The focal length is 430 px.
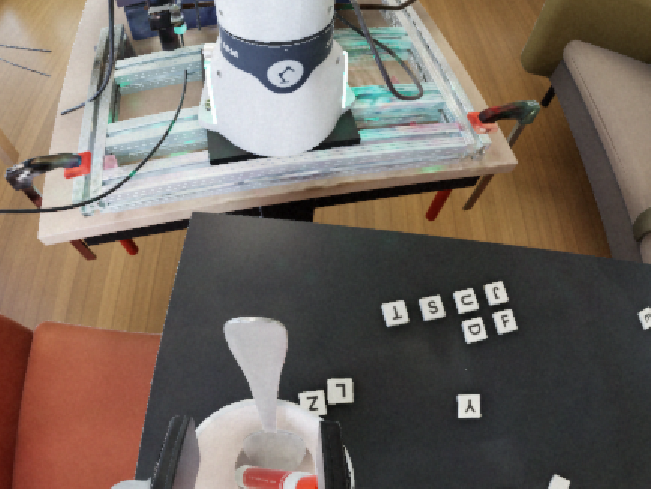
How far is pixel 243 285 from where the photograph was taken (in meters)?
0.350

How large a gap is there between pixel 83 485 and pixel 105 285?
76.3 centimetres

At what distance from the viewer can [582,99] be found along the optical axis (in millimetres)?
1397

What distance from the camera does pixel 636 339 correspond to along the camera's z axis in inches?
13.69

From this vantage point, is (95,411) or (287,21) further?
(95,411)

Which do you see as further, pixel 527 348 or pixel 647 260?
pixel 647 260

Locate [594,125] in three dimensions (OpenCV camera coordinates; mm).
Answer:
(1007, -442, 1336)

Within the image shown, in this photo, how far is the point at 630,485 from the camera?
11.17 inches

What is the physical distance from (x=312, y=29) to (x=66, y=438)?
79.6 cm

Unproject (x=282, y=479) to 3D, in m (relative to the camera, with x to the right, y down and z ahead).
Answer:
(-0.022, 0.130, 0.212)

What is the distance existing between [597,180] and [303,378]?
1.467 metres

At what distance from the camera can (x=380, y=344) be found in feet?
1.101

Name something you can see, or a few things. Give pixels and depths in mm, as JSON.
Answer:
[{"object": "red marker", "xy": [260, 479], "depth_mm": 233}, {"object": "silver spoon", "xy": [254, 347], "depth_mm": 160}]

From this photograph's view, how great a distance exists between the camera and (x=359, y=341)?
1.101 feet

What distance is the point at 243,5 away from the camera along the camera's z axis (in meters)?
0.303

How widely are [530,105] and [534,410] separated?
363 mm

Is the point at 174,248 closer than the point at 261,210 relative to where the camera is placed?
No

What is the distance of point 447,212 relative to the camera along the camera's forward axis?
1.478m
